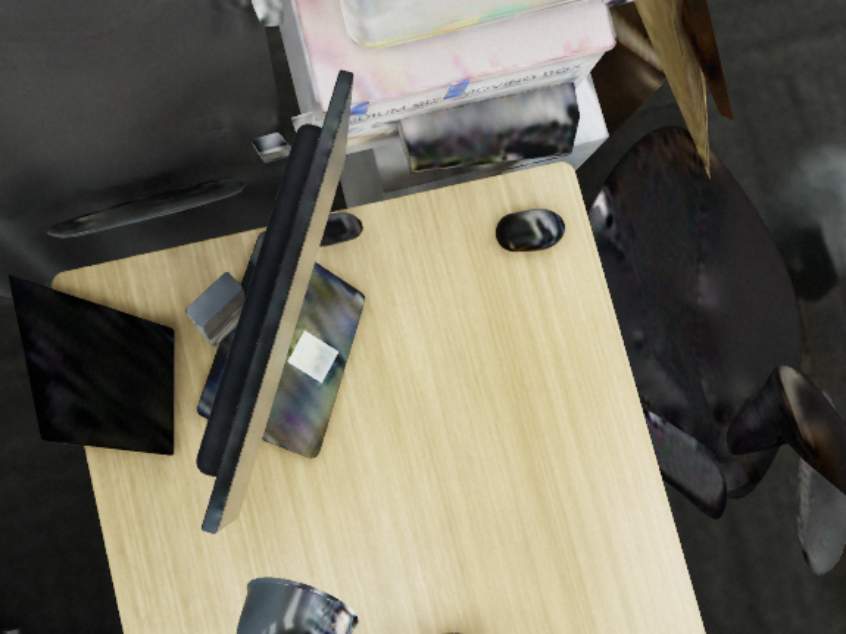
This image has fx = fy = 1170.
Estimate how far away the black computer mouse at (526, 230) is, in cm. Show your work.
Actual size ≈ 9.6 cm
Edges: (495, 230), (564, 230)
Apparent size = 564 - 495 = 69 px
Depth = focal length * actual size / apparent size = 1170 * 9.6 / 69 = 162.8 cm
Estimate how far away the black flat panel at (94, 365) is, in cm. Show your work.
Actual size ≈ 20.4 cm
Edges: (25, 358), (175, 375)
Apparent size = sqrt((175 - 25)^2 + (375 - 358)^2) = 151 px
Depth = focal length * actual size / apparent size = 1170 * 20.4 / 151 = 158.1 cm
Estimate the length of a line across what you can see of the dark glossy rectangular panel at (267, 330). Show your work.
Actual size ≈ 48.1 cm
Edges: (207, 532), (346, 70)
Apparent size = sqrt((346 - 207)^2 + (532 - 70)^2) = 482 px
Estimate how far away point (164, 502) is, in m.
1.587
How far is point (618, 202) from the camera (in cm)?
194.3
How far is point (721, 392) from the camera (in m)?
1.895
